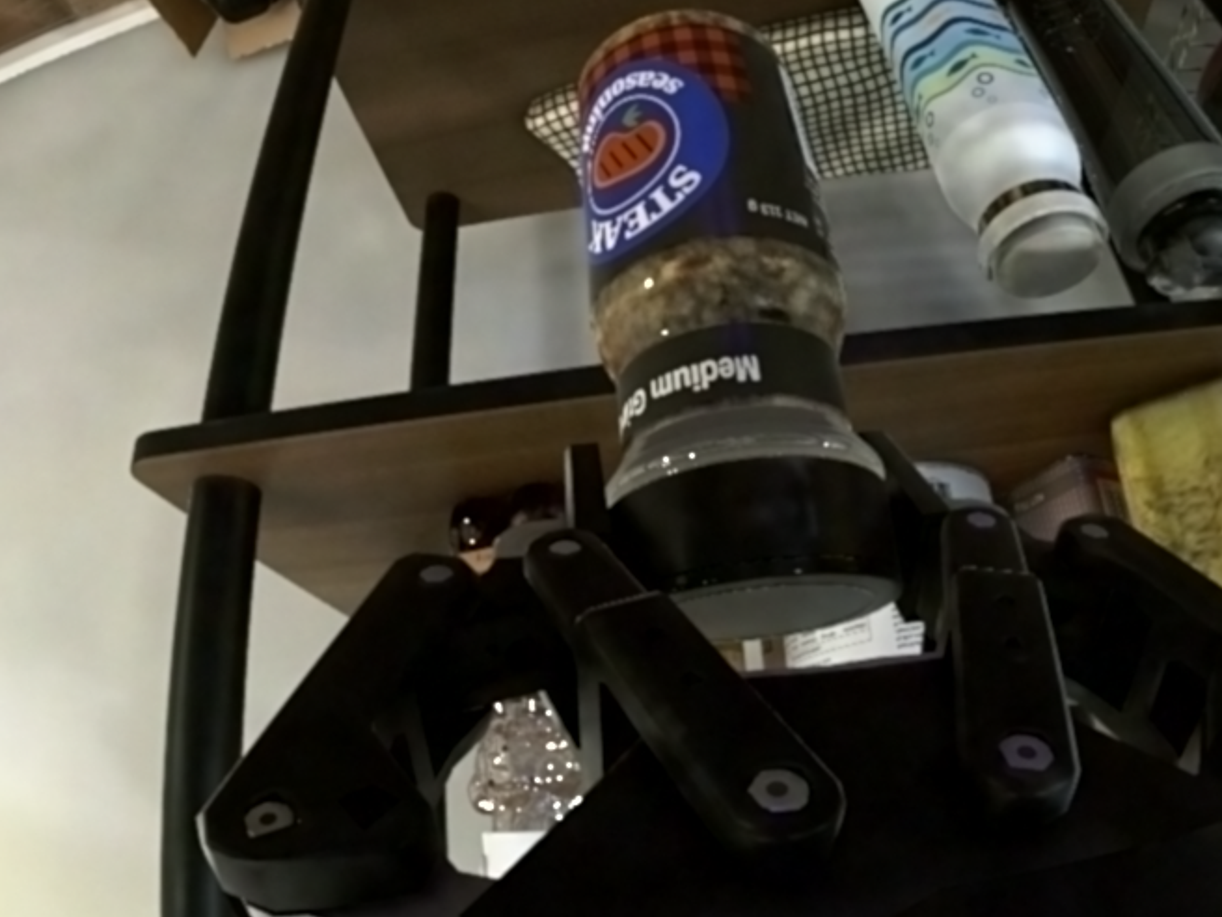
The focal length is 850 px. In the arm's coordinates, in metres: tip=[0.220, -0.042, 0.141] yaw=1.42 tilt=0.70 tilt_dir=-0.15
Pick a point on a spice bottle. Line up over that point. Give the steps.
Spice bottle: pixel (660, 123)
Spot straight below the gripper: (677, 135)
Gap right in the picture ≈ -0.010 m
Gap up in the picture ≈ 0.041 m
Picture right, in the arm's axes = (cos(yaw), sin(yaw)) = (cos(1.42), sin(1.42)) = (0.150, 0.989)
Picture up, in the arm's axes = (-sin(yaw), cos(yaw)) = (-0.989, 0.150)
Move = gap right · picture right + gap up · picture up = -0.010 · (0.150, 0.989) + 0.041 · (-0.989, 0.150) = (-0.042, -0.004) m
Goal = tip + move = (0.220, -0.042) + (-0.042, -0.004) = (0.178, -0.046) m
Length of the move = √((-0.042)² + (-0.004)²) = 0.042 m
Lined up before the move (within 0.02 m)? 0.042 ≥ 0.02, so no
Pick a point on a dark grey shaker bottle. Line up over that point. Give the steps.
Dark grey shaker bottle: pixel (1118, 101)
Spot straight below the gripper: (677, 135)
Gap right in the picture ≈ 0.281 m
Gap up in the picture ≈ -0.110 m (measured parallel to the ground, though from here the point appears above the landing spot)
Picture right, in the arm's axes = (cos(yaw), sin(yaw)) = (cos(1.42), sin(1.42)) = (0.150, 0.989)
Picture up, in the arm's axes = (-sin(yaw), cos(yaw)) = (-0.989, 0.150)
Move = gap right · picture right + gap up · picture up = 0.281 · (0.150, 0.989) + (-0.110) · (-0.989, 0.150) = (0.151, 0.261) m
Goal = tip + move = (0.220, -0.042) + (0.151, 0.261) = (0.371, 0.219) m
Length of the move = √(0.151² + 0.261²) = 0.302 m
Lined up before the move (within 0.02 m)? 0.302 ≥ 0.02, so no
